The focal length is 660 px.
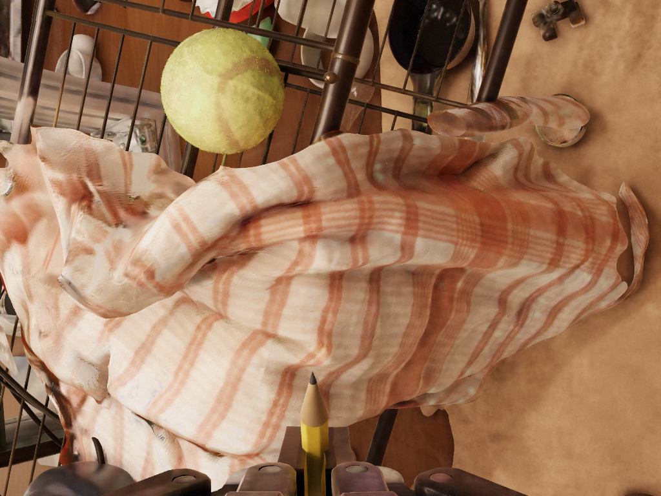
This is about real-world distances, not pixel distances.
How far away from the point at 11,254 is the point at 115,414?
138mm

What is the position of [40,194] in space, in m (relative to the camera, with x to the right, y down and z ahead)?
(-0.186, -0.034, 0.425)

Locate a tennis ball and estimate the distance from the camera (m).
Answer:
(230, 73), 0.319 m

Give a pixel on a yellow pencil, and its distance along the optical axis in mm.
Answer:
[318, 427], 163 mm

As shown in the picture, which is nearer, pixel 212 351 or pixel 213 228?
pixel 213 228

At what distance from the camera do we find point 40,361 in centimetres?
46.5

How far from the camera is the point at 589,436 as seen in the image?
56.4cm

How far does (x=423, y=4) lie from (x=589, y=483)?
1.525ft

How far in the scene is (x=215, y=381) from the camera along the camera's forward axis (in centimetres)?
35.6

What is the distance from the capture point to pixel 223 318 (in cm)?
35.5

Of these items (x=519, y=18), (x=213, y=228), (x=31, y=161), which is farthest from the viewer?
(x=519, y=18)

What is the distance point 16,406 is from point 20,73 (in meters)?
0.63

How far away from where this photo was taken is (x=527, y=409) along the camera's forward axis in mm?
594

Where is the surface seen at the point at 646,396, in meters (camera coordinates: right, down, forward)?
(0.258, 0.121, 0.539)

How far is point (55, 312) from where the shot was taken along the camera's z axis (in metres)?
0.41

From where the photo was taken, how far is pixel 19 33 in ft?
3.48

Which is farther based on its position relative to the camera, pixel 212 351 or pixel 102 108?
pixel 102 108

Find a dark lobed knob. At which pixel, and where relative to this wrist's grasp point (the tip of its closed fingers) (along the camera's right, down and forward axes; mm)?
(548, 20), offset (194, -261, 383)

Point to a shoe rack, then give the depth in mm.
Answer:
(343, 46), 331 mm

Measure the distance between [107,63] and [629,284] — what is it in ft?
2.55

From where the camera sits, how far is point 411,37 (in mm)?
655
